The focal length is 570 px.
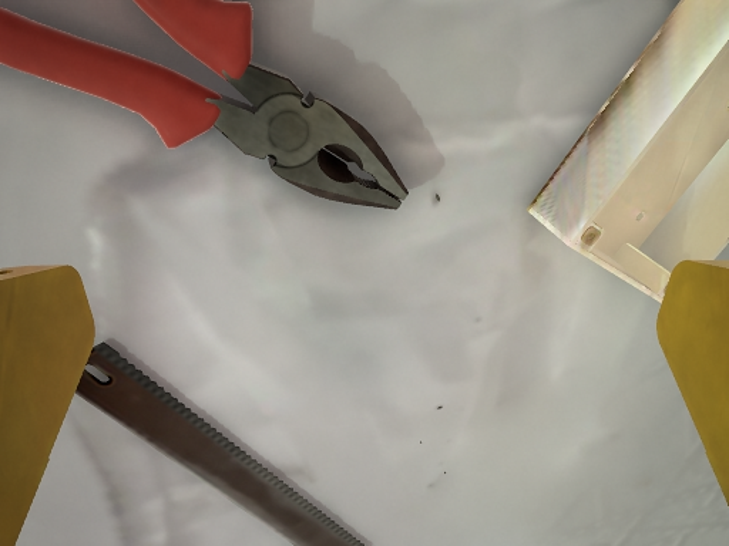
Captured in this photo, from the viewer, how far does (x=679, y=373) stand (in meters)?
0.089

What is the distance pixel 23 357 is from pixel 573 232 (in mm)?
191

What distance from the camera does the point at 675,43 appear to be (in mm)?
212

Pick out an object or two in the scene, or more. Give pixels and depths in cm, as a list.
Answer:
- dark metal blade [127, 395]: 24.1 cm
- red handled pliers [202, 30]: 17.2 cm

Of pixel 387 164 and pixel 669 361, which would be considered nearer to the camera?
pixel 669 361

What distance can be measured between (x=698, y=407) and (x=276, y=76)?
0.153 metres

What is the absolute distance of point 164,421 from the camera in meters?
0.252

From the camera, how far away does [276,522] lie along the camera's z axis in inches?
11.77

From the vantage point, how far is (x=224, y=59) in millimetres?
177

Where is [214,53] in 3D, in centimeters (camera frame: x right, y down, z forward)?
(-4.7, -6.8, 17.6)

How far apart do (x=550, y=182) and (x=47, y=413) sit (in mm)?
210

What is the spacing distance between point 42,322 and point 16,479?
0.021 metres

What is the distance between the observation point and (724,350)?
79 mm

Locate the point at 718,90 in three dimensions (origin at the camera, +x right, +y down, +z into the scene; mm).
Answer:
(150, -77, 239)

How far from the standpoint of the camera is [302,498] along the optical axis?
0.295m

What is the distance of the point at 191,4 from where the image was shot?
0.168 meters

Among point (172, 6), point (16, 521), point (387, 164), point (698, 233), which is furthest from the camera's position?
point (698, 233)

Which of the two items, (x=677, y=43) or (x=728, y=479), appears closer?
(x=728, y=479)
